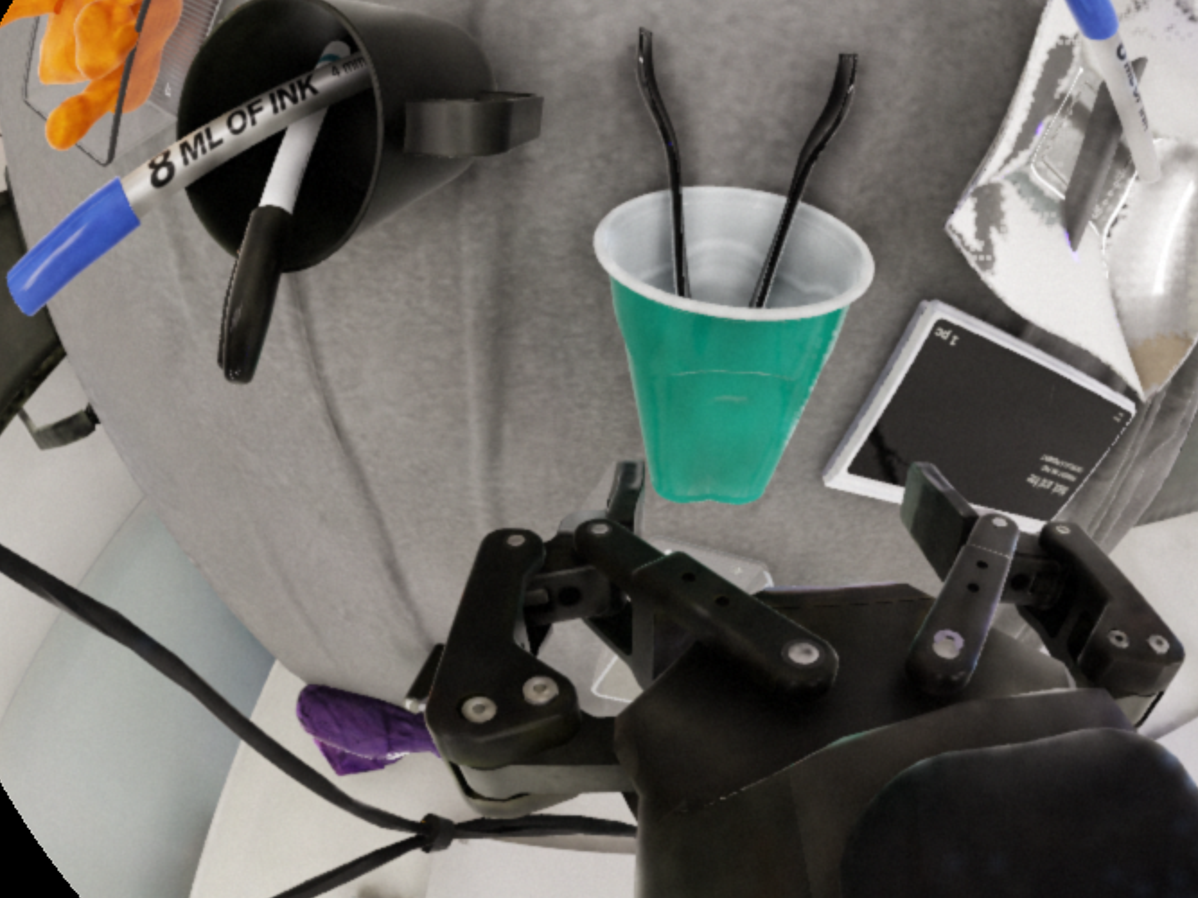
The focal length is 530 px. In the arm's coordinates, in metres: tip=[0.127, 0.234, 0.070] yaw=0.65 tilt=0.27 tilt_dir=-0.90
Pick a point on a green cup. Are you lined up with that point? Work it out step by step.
Green cup: at (724, 387)
Spot straight below the gripper: (765, 429)
Error right in the picture ≈ -0.018 m
Error up in the picture ≈ 0.025 m
Picture right, in the arm's axes = (cos(yaw), sin(yaw)) = (cos(0.65), sin(0.65)) = (0.796, 0.605)
Picture up, in the arm's axes = (-sin(yaw), cos(yaw)) = (-0.605, 0.796)
Move = error right × picture right + error up × picture up = -0.018 × (0.796, 0.605) + 0.025 × (-0.605, 0.796) = (-0.029, 0.009) m
Goal = tip + move = (0.127, 0.234) + (-0.029, 0.009) = (0.098, 0.243) m
Length of the move = √((-0.029)² + 0.009²) = 0.030 m
Lined up (within 0.02 m)? 0.030 ≥ 0.02, so no
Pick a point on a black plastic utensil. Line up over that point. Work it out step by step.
Black plastic utensil: at (836, 103)
Spot straight below the gripper: (765, 429)
Error right in the picture ≈ 0.027 m
Error up in the picture ≈ 0.115 m
Picture right, in the arm's axes = (cos(yaw), sin(yaw)) = (cos(0.65), sin(0.65)) = (0.796, 0.605)
Picture up, in the arm's axes = (-sin(yaw), cos(yaw)) = (-0.605, 0.796)
Move = error right × picture right + error up × picture up = 0.027 × (0.796, 0.605) + 0.115 × (-0.605, 0.796) = (-0.048, 0.108) m
Goal = tip + move = (0.127, 0.234) + (-0.048, 0.108) = (0.079, 0.342) m
Length of the move = √((-0.048)² + 0.108²) = 0.118 m
Lined up before moving (within 0.02 m)? 0.118 ≥ 0.02, so no
